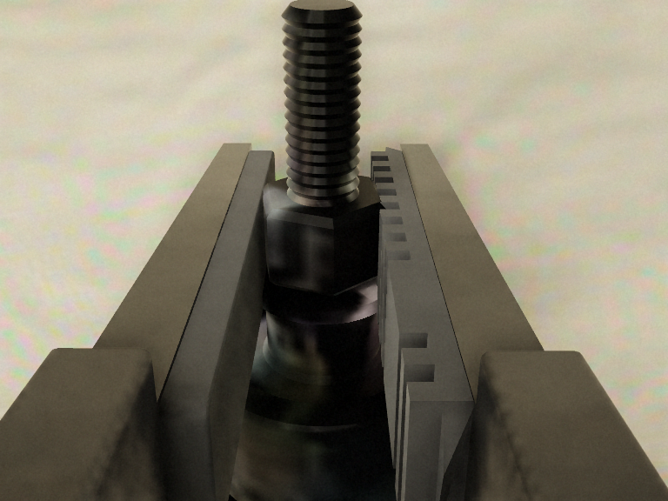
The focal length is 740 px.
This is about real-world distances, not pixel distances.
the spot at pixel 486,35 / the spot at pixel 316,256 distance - 0.048 m
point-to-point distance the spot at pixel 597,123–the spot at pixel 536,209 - 0.015 m
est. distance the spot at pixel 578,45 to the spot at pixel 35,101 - 0.078 m
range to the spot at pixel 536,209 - 0.112 m
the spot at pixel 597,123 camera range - 0.108 m
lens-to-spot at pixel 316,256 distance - 0.074 m
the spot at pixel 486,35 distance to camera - 0.103 m
